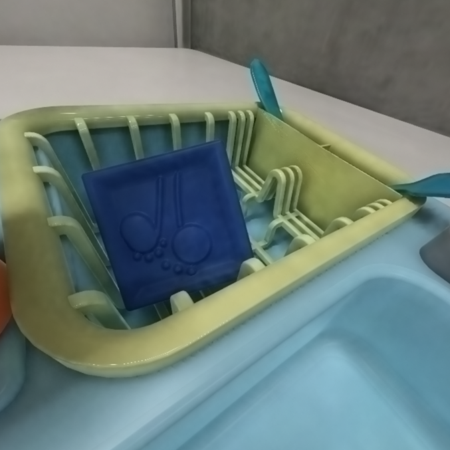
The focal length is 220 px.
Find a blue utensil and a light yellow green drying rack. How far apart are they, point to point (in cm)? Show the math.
Blue utensil: pixel (260, 78), depth ~ 16.5 cm
Light yellow green drying rack: pixel (284, 159), depth ~ 16.2 cm
Gap across the image ~ 6.3 cm
Depth gap = 16.5 - 16.2 = 0.3 cm
Total distance = sqrt(gap across the image**2 + depth gap**2) = sqrt(6.3**2 + 0.3**2) = 6.3 cm
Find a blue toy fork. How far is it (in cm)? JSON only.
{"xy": [427, 185], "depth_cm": 10.8}
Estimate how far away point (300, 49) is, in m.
0.708
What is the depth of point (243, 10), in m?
0.740
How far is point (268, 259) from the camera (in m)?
0.149
